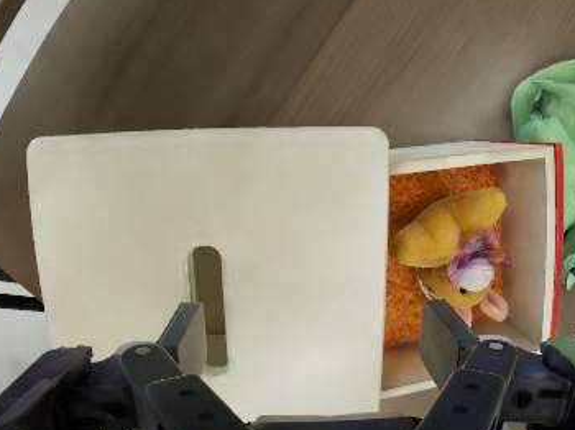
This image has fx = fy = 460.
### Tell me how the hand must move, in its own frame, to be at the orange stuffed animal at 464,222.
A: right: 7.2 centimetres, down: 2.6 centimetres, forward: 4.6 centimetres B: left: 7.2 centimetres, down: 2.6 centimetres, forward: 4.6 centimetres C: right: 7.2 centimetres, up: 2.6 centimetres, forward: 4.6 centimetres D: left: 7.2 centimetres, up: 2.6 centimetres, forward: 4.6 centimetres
C: right: 7.2 centimetres, up: 2.6 centimetres, forward: 4.6 centimetres

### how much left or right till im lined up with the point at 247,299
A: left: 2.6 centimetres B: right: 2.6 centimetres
A: left: 2.6 centimetres

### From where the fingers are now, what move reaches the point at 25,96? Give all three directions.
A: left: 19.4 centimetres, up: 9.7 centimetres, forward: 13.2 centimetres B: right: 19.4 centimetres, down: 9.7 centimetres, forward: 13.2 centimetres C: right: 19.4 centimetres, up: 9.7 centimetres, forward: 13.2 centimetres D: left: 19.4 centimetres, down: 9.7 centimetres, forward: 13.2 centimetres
A: left: 19.4 centimetres, up: 9.7 centimetres, forward: 13.2 centimetres

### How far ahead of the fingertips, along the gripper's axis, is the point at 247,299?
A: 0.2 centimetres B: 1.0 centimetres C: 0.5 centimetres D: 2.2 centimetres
D: 2.2 centimetres

